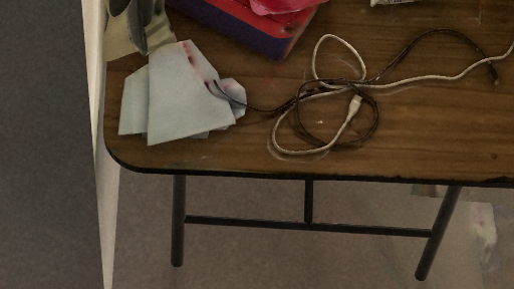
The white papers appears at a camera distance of 2.3 metres.
